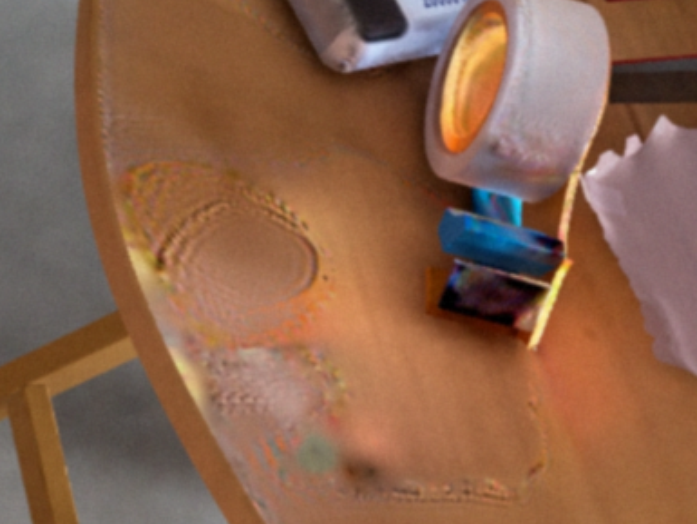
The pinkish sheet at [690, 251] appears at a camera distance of 40.6 in.
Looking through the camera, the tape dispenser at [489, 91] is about 38.3 in away.
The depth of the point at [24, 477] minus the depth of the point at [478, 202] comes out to 14.6 in.
